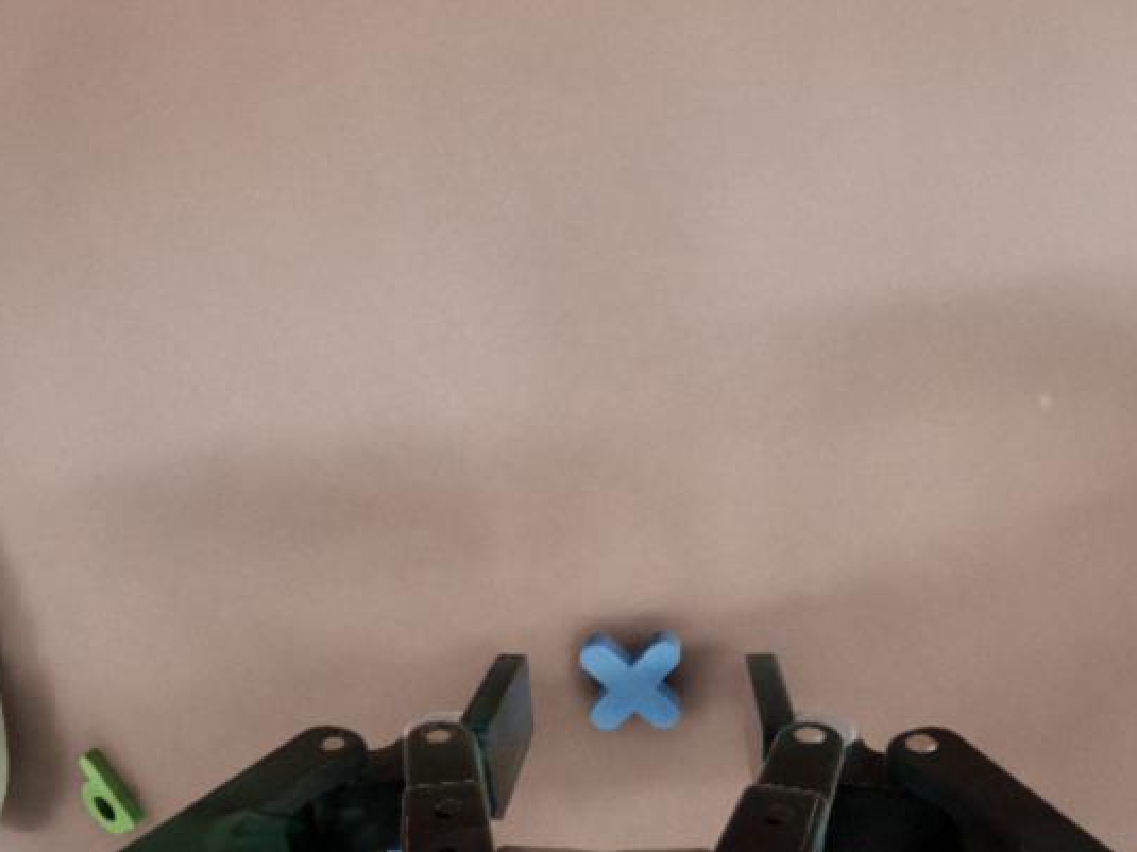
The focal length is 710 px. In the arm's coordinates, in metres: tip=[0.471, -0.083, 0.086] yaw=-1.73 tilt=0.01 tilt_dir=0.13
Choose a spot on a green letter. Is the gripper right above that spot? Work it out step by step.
Green letter: at (124, 812)
Going straight down, the gripper lands at: (643, 673)
Offset right in the image ≈ -0.194 m
Offset up in the image ≈ -0.076 m
Image right, in the arm's axes = (cos(yaw), sin(yaw)) = (cos(-1.73), sin(-1.73)) = (-0.159, -0.987)
Image up, in the arm's axes = (-sin(yaw), cos(yaw)) = (0.987, -0.159)
Move = offset right × image right + offset up × image up = -0.194 × (-0.159, -0.987) + (-0.076) × (0.987, -0.159) = (-0.044, 0.204) m
New position = tip + move = (0.471, -0.083) + (-0.044, 0.204) = (0.427, 0.121) m
Distance to move = √((-0.044)² + 0.204²) = 0.209 m
Lined up (within 0.02 m)? 0.209 ≥ 0.02, so no
